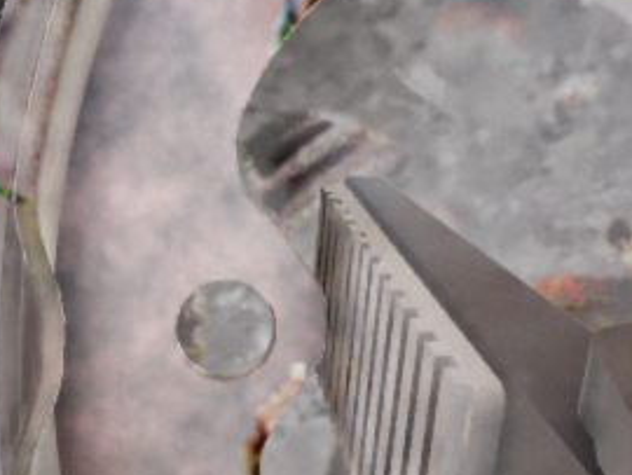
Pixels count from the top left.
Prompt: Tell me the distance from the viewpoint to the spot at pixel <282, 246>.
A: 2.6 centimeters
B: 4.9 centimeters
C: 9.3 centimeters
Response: C

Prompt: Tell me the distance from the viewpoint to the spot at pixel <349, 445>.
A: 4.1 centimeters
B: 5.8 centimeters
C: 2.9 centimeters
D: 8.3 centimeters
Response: D

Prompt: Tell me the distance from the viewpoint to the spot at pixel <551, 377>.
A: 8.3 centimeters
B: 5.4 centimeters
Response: B

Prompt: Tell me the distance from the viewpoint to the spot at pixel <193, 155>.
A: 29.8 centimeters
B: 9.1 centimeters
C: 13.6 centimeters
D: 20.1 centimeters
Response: B

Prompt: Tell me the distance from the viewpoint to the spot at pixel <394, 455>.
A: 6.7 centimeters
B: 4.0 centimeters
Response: A

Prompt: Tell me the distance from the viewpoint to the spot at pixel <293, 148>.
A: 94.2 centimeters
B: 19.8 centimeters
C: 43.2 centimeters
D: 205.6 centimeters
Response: B

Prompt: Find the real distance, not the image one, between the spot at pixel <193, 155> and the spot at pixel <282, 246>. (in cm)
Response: 1.4 centimeters

